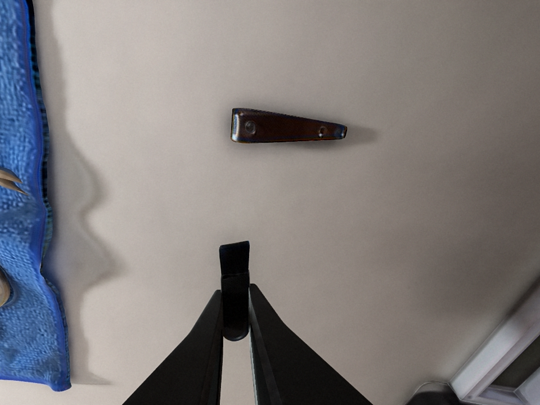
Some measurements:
Input: Which is further into the scene, the small black brush at <229, 253> or the spot at <16, 295>?
Output: The spot at <16, 295>
Input: depth check: the spot at <514, 365> beyond the spot at <233, 129>? Write 1 for yes and 0 for no.
Output: 1
Input: Report the point-to-point distance between the spot at <233, 129> and the small black brush at <229, 253>. In cm, please. Round it.
Output: 5 centimetres
Input: What depth would a depth sensor at the camera report for the nail clipper at <309, 130> in cm? Round it.
Output: 11 centimetres
Input: please estimate depth for the spot at <36, 74>
In cm, please. Round it.
Output: 9 centimetres
